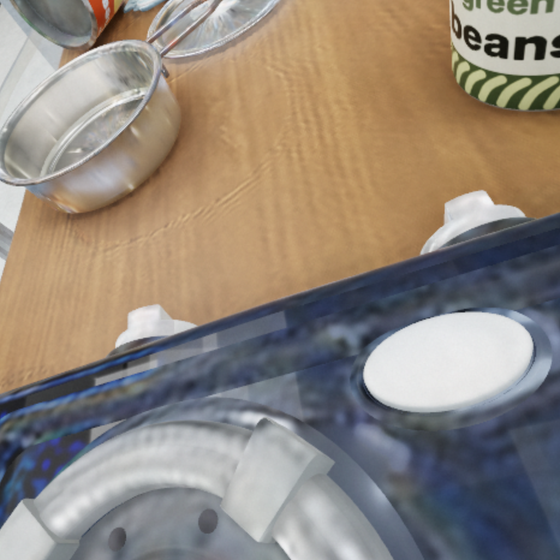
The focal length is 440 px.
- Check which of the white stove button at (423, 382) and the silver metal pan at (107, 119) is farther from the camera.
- Probably the silver metal pan.
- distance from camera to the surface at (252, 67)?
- Estimated at 231 millimeters.
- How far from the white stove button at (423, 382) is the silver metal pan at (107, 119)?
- ~244 millimeters
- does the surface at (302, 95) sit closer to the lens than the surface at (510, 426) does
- no
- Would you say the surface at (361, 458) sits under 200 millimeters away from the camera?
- yes
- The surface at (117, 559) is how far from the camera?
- That's 83 millimeters.
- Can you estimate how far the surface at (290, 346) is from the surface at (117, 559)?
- Looks like 52 millimeters.
